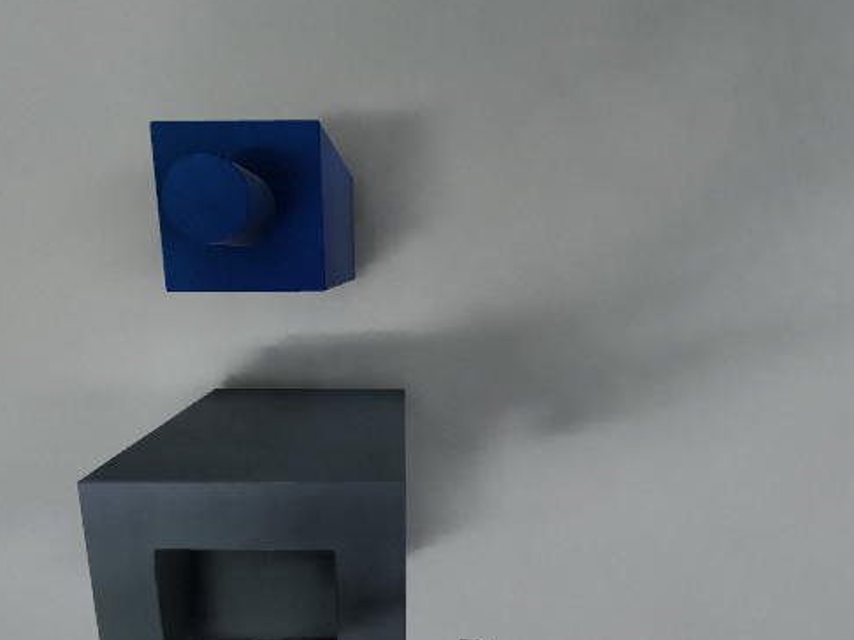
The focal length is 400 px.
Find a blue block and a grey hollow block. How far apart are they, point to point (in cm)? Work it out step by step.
Blue block: pixel (215, 238), depth ≈ 8.9 cm
Grey hollow block: pixel (248, 516), depth ≈ 10.9 cm
Gap across the image ≈ 7.2 cm
Depth gap = 10.9 − 8.9 = 2.0 cm
Distance = √(gap across the image² + depth gap²) = √(7.2² + 2.0²) = 7.5 cm
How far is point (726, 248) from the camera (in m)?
0.175
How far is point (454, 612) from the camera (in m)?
0.206
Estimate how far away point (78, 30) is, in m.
0.163
